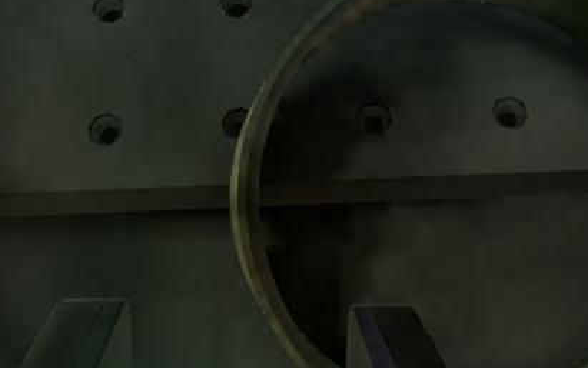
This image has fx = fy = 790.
Check whether the distance from the camera to point 478,83 exceeds 21 cm.
Answer: No
how far is it point 345,76 to point 417,23
Answer: Approx. 1.8 cm
Quick check: how far is point 203,42 from point 66,168?
Answer: Approx. 3.6 cm
Is the camera more than 9 cm away from point 345,76?
Answer: Yes
distance point 42,122 and point 478,83
Answer: Approx. 8.3 cm
